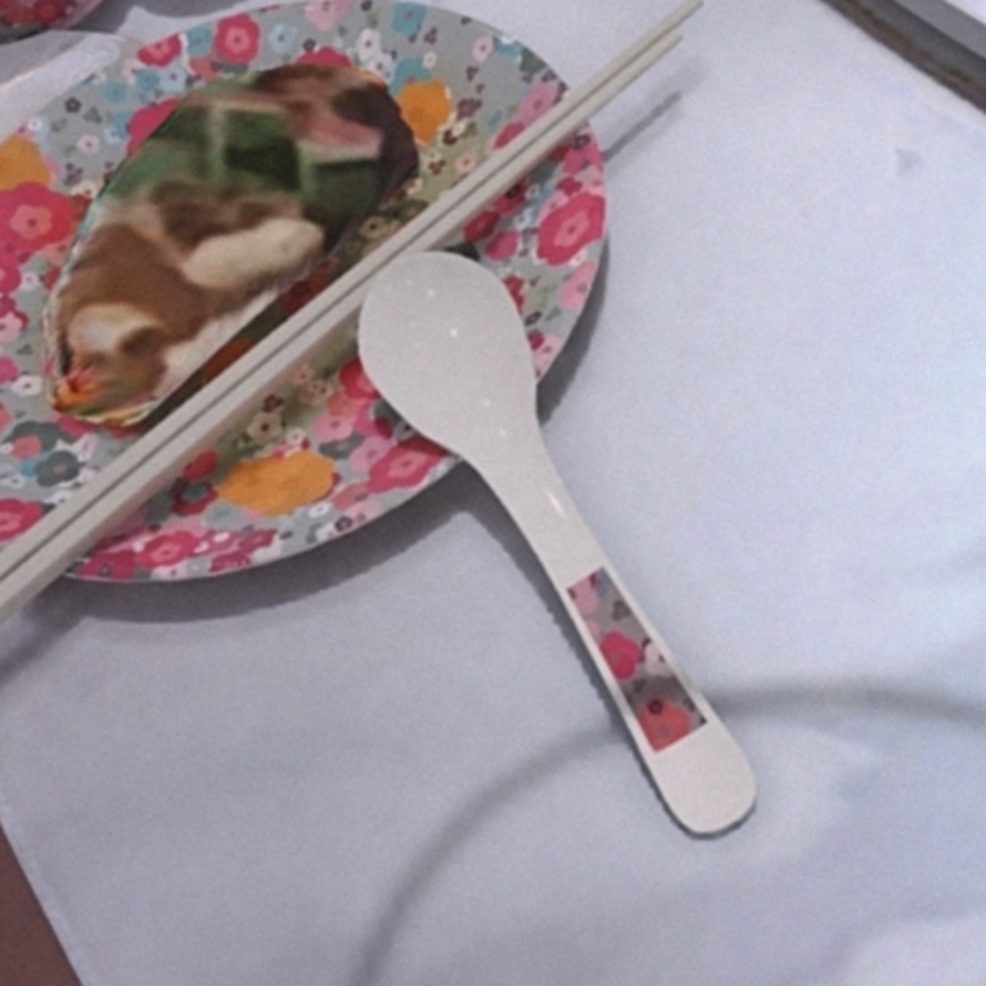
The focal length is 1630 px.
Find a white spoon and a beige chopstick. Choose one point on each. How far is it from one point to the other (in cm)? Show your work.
White spoon: at (463, 383), depth ≈ 40.6 cm
Beige chopstick: at (93, 523), depth ≈ 40.4 cm
Difference in the image plane ≈ 9.8 cm
Depth difference = 40.6 - 40.4 = 0.2 cm
Straight-line distance = √(difference in the image plane² + depth difference²) = √(9.8² + 0.2²) = 9.8 cm
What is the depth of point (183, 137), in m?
0.507
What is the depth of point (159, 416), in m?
0.453
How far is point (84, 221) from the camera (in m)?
0.508
